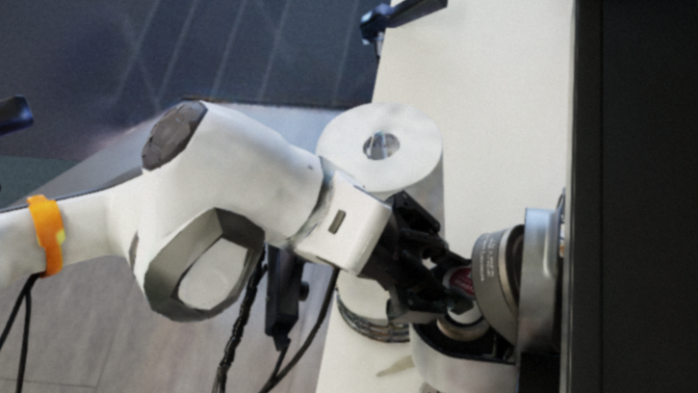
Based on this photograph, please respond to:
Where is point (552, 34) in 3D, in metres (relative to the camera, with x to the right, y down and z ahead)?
(0.352, -0.281, 1.616)

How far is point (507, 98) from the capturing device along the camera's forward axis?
1535 mm

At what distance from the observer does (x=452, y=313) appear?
95.8 cm

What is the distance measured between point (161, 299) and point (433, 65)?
3.082 feet

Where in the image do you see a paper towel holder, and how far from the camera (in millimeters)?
(349, 322), 1304 millimeters

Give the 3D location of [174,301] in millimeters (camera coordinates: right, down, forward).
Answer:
(-141, 85, 756)

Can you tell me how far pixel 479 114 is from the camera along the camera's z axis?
1.521 meters

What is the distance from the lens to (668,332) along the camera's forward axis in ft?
1.782

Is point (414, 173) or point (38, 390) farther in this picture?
point (38, 390)

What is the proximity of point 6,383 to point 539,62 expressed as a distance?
1.518m

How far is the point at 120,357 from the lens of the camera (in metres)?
2.295

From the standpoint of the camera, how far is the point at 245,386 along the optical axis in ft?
7.273

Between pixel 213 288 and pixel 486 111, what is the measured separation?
858 millimetres

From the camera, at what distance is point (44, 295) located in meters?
2.426

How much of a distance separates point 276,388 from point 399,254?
140.8cm

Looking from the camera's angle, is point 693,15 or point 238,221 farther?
point 238,221

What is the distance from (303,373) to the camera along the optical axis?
87.56 inches

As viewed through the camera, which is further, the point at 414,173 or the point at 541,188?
the point at 541,188
